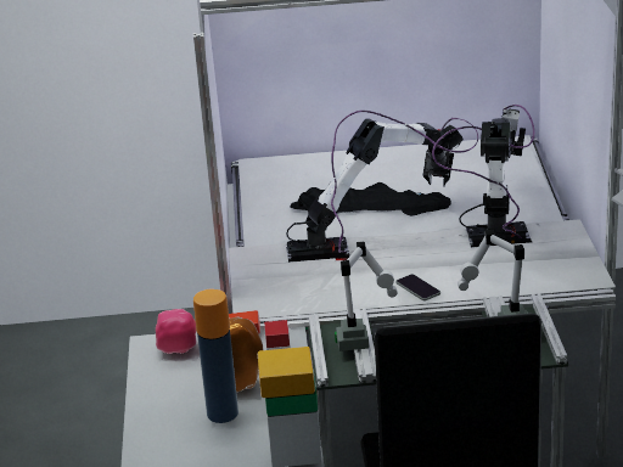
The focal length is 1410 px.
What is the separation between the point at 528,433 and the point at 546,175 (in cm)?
166.1

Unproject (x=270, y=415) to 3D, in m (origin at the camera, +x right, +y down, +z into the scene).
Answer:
(-0.106, 0.474, 3.668)

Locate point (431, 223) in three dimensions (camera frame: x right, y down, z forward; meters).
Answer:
(0.416, -0.036, 4.881)

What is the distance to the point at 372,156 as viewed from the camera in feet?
15.265

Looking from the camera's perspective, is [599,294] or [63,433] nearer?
[599,294]

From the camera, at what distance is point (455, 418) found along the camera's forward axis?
3.681m

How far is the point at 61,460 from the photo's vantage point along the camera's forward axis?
5.073 metres

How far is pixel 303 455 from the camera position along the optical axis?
3.737 meters

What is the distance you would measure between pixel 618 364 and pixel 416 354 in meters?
2.039

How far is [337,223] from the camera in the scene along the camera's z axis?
4923mm

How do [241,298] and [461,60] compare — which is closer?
[241,298]

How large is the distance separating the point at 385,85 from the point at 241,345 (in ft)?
5.546

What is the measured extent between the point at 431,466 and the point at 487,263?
1031 millimetres

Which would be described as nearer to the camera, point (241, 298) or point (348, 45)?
point (241, 298)

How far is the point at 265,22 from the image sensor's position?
5.180 metres

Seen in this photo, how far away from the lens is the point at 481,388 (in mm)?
3641

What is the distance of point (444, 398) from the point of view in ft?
11.966
